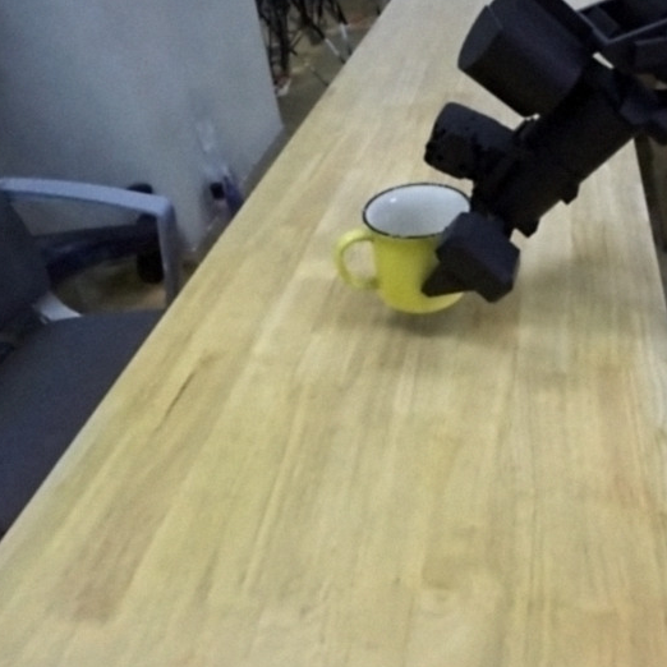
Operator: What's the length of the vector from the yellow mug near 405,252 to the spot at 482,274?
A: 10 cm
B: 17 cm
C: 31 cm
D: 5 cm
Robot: A
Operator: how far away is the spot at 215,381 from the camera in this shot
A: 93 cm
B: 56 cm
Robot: B
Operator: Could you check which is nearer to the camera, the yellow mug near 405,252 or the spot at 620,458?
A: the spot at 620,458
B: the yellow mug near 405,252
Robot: A
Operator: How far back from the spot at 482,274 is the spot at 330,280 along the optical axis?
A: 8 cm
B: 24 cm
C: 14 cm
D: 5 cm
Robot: B
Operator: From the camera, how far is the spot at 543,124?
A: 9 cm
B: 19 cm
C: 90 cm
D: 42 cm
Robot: D
